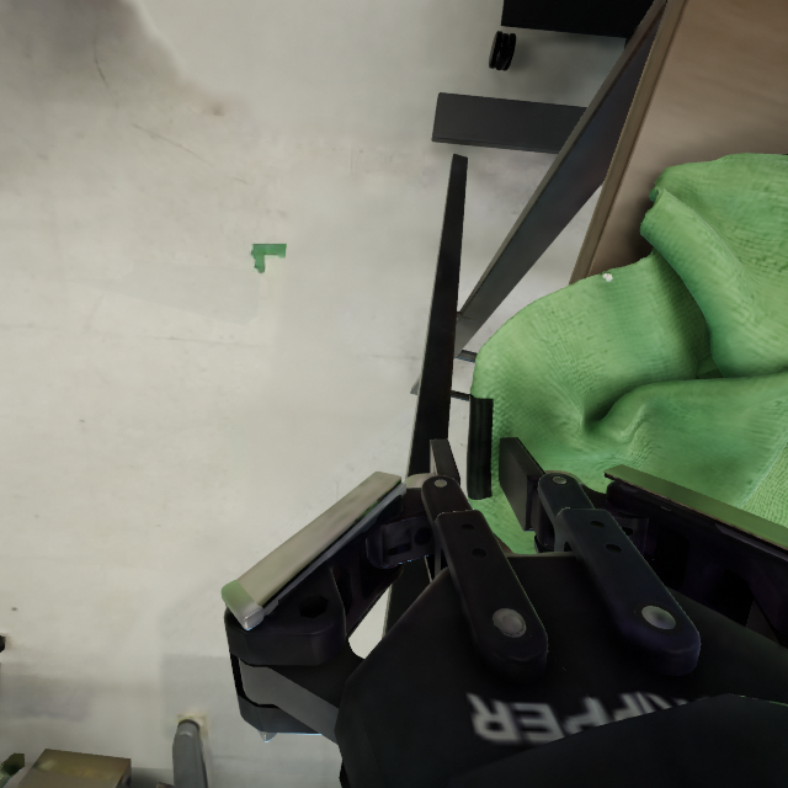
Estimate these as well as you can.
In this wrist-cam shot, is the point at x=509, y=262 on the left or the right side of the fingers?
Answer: Right
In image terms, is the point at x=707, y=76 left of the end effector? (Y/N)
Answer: N
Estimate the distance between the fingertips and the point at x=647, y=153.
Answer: 5.4 in
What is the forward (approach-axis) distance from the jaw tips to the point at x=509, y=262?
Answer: 8.0 in
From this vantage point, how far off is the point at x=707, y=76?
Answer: 5.6 in
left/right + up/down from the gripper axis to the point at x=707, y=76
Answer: Right by 3.2 in; up by 5.7 in
